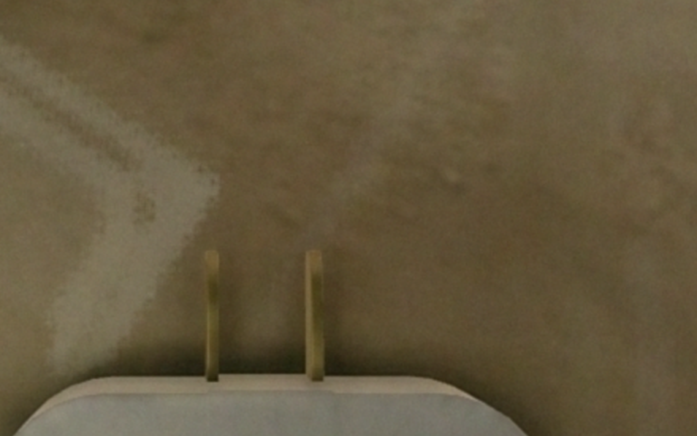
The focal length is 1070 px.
Find the depth of the point at x=670, y=362. Answer in a sentence.
It's about 14.8 cm away.

Does the point at x=179, y=378 fall at a range of less than 18 cm from the camera?
yes

How far back from the lens is the point at x=148, y=205? Tell me briefly.
Somewhere near 13.8 cm.

Give me the range from the camera to the point at x=501, y=186. Answer in a sentence.
I'd say 14.5 cm.

Work out how far the point at x=639, y=390 is from the camera's viewpoint. Answer in a sentence.
The depth is 14.7 cm.

What's the spatial distance between the point at x=293, y=260 and the point at x=148, y=205? Tell me briefly.
Looks like 2.0 cm.

I want to know how far the point at x=458, y=230 is from the camera. Answer in a sentence.
The depth is 14.4 cm.

I want to know how far the point at x=293, y=260 is from the camera. Answer in a sentence.
The depth is 14.1 cm.

